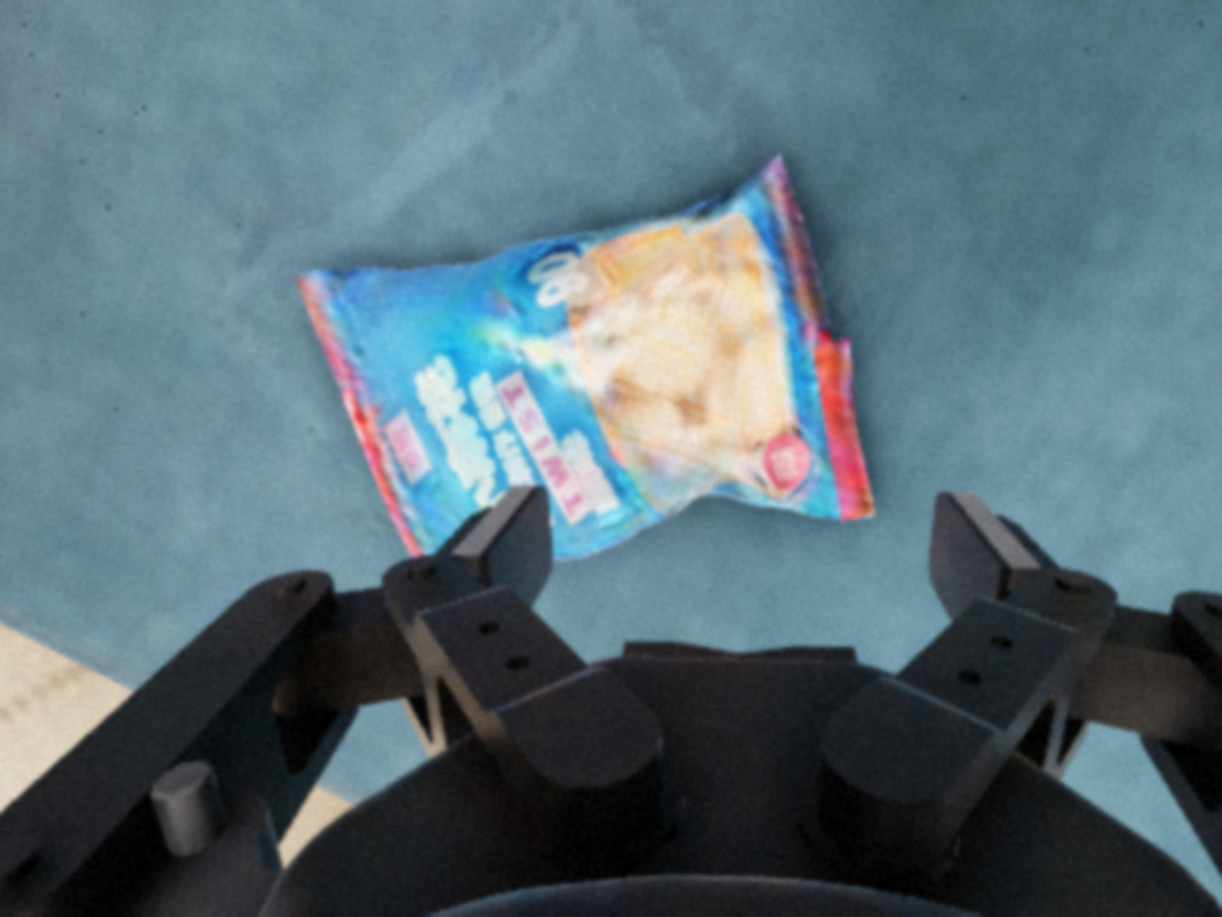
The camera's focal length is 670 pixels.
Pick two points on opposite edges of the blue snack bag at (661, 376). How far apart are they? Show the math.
True size: about 17.0 cm
Opposite edges: (364, 449), (829, 335)
Size in pixels = sqrt((829 - 364)^2 + (449 - 335)^2) = 479 px
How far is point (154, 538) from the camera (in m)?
0.280
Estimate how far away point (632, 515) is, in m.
0.227
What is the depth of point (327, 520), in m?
0.272
